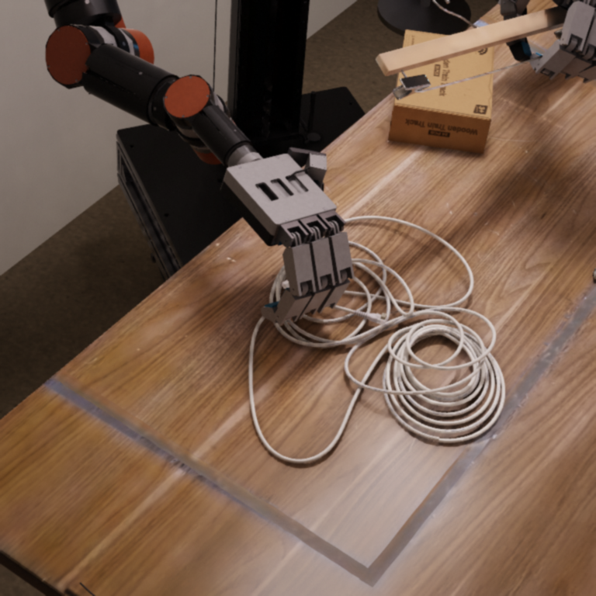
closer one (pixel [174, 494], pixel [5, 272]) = pixel [174, 494]
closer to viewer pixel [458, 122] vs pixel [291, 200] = pixel [291, 200]
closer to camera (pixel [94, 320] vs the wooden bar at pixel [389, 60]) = the wooden bar at pixel [389, 60]
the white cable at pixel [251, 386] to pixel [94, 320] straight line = 4 feet
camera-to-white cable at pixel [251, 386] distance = 6 feet
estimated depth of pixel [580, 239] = 7 feet
